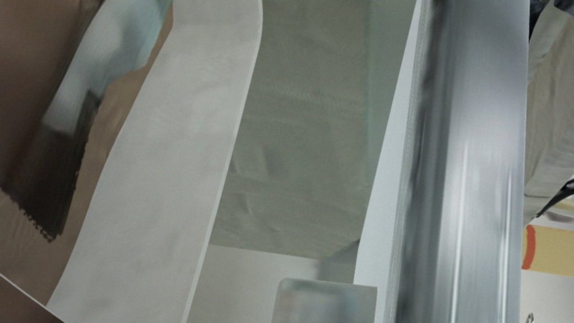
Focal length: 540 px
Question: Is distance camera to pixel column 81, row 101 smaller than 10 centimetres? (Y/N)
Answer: N.

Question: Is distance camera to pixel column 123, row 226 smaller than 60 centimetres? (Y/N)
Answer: Y.

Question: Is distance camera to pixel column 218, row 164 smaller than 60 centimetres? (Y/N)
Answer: Y.

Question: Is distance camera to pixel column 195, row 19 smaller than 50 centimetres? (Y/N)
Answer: Y.

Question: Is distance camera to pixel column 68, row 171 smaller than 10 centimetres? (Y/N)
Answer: N.

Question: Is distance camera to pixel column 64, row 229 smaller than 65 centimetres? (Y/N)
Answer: Y.

